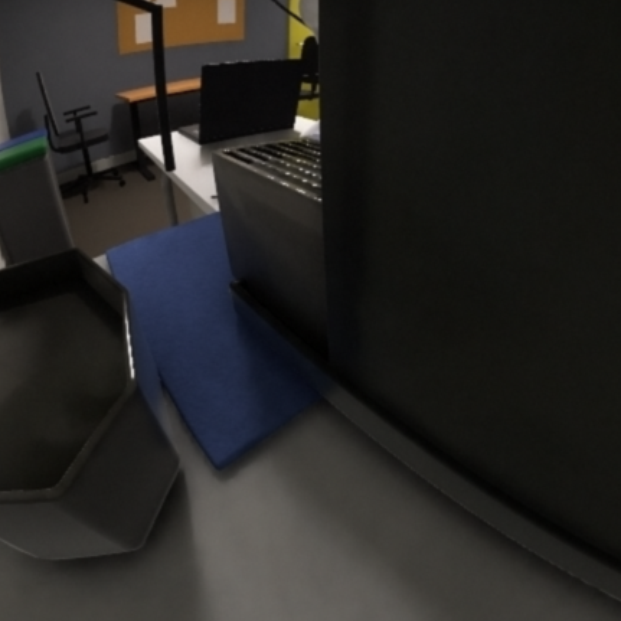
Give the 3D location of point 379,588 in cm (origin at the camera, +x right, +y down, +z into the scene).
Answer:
(1.8, 9.3, 10.0)

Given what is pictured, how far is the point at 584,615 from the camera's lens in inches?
2.94

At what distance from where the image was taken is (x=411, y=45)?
58 millimetres

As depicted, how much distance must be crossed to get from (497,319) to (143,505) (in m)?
0.12

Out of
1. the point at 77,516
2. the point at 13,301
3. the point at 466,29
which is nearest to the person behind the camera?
the point at 466,29

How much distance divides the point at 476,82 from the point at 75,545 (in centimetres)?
16.3

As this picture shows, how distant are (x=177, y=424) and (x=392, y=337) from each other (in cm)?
10.3

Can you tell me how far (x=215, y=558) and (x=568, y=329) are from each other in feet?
0.42

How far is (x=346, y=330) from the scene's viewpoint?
125 millimetres

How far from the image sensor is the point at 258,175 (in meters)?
0.14

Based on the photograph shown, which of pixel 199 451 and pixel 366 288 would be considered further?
pixel 199 451

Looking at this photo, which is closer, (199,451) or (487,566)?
(487,566)

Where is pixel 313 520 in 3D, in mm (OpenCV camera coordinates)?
(-1, 76, 121)

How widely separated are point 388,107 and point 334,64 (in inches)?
0.77

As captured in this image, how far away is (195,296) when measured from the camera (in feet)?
0.70

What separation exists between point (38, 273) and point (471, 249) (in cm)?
20.9

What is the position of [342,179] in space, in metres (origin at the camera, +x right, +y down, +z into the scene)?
(0.008, -0.034, 0.093)

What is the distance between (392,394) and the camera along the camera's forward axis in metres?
0.12

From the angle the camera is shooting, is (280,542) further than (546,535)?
Yes

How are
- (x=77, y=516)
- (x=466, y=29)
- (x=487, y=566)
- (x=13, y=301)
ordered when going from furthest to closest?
(x=13, y=301) > (x=487, y=566) > (x=77, y=516) > (x=466, y=29)

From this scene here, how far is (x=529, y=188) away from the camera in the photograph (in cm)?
5.5

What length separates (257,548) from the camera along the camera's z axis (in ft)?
0.37

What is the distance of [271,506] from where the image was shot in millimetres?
126
